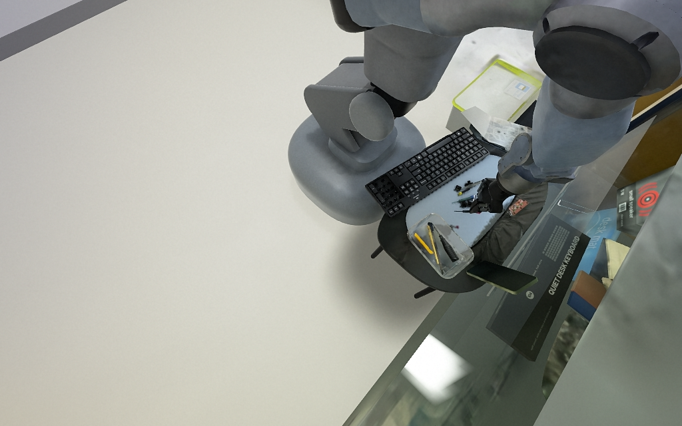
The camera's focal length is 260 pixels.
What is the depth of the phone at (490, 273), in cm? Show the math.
Real size ≈ 16.1 cm
Edge pixels: (470, 267), (528, 286)
Size in the image = √((528 - 470)² + (286 - 267)²) = 61 px
Depth = focal length · real size / size in the image = 260 · 16.1 / 61 = 68.6 cm
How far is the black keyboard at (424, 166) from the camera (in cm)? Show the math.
Real size ≈ 13.5 cm
Edge pixels: (416, 154), (438, 187)
Size in the image = √((438 - 416)² + (187 - 154)²) = 40 px
Depth = focal length · real size / size in the image = 260 · 13.5 / 40 = 87.8 cm
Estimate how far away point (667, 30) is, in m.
0.13
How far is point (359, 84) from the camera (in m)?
0.79
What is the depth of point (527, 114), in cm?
138.6
